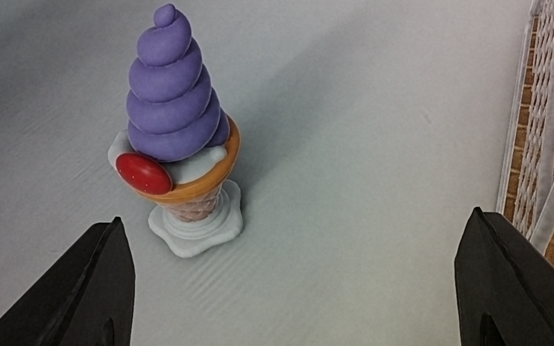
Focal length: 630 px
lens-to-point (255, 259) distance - 10.2 in.
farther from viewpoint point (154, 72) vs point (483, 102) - Point (483, 102).
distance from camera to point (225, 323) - 9.6 in.
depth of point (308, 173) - 11.3 in.
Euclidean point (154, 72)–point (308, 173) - 4.1 in.
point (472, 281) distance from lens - 3.7 in.
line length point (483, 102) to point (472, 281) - 8.9 in.
